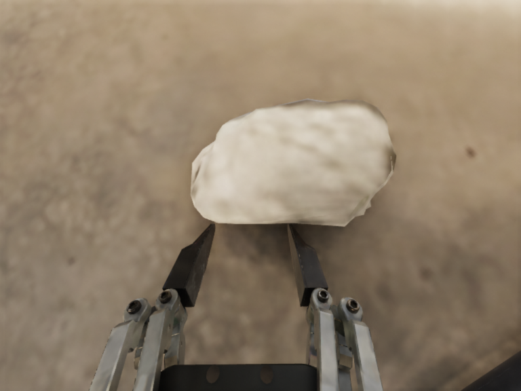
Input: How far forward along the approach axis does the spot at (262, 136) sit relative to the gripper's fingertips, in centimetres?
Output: 1.0 centimetres.
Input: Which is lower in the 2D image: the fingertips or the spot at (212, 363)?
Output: The spot at (212, 363).
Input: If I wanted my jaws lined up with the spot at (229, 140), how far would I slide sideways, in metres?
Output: 0.016 metres left.
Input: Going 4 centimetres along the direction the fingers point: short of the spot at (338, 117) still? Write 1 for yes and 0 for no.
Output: 0
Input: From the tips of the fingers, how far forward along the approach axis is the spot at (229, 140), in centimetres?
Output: 2.0 centimetres.
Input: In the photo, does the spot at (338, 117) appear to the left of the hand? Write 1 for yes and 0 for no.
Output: 0
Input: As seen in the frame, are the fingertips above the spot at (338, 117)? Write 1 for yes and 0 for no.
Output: 0.
